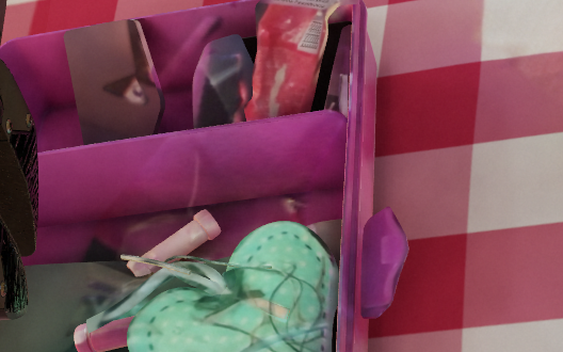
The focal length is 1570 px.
[INFO] sensor-to-pale pink cylinder at [207, 225] distance (inches): 25.3
[INFO] depth to the spot at pixel [268, 248] (inches): 22.7
[INFO] line length the flat brownish-mauve slab at [128, 106] to the pale pink cylinder at [207, 225] (inches): 2.9
[INFO] the spot at pixel [269, 8] depth (inches): 24.6
